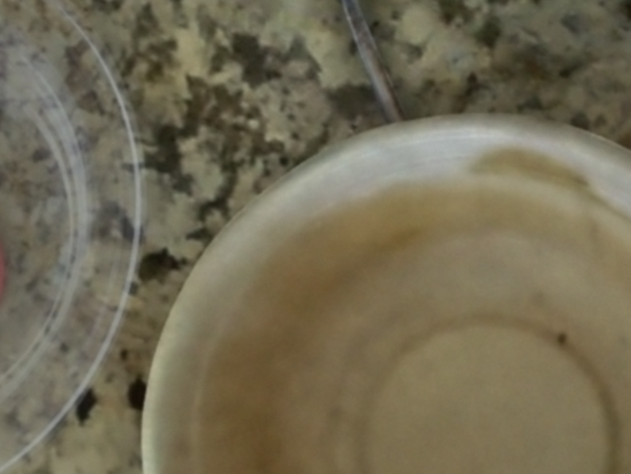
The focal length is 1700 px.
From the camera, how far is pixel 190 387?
0.56 m

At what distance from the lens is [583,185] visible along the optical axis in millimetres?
543

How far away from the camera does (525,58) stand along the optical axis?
608mm

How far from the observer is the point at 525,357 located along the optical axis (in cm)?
58.3

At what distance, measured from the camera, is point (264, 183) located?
62.5 cm

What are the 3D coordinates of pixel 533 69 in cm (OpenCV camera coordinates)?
(7.6, -5.8, 60.6)

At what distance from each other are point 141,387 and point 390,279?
4.04 inches

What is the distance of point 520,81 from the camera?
607mm

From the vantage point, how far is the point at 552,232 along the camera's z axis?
57.3cm

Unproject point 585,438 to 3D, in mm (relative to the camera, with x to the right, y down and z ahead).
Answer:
(90, 67, 573)

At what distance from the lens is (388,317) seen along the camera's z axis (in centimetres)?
59.8

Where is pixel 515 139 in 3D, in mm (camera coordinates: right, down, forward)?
(62, -30, 539)

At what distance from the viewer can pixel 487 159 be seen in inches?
21.66

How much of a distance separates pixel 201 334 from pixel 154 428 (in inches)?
1.39
